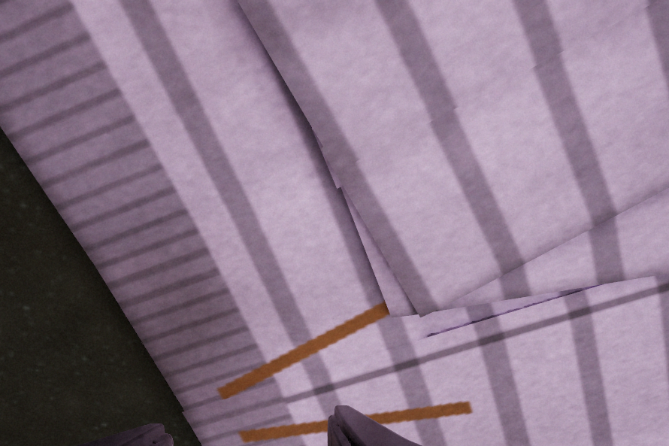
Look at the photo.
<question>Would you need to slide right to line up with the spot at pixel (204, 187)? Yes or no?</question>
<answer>No</answer>
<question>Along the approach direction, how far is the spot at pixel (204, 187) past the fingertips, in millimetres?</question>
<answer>57</answer>
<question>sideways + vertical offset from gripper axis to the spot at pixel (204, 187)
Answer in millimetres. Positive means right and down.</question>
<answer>(-16, -38)</answer>
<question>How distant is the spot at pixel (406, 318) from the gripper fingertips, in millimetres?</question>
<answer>79</answer>
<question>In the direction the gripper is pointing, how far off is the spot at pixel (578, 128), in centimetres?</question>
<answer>4.7</answer>
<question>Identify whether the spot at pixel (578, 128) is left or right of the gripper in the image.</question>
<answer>right</answer>
